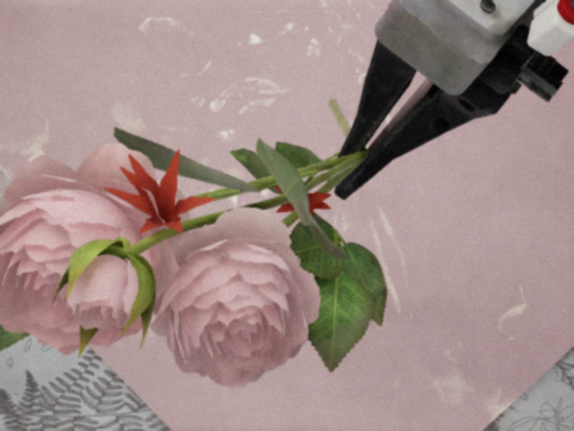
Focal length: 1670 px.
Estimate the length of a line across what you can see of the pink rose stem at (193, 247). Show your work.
Real size ≈ 7.3 cm
Opposite edges: (184, 372), (200, 163)
Apparent size = sqrt((200 - 184)^2 + (372 - 163)^2) = 210 px
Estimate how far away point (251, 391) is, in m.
0.993
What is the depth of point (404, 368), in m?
0.998
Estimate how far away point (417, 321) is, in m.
1.014
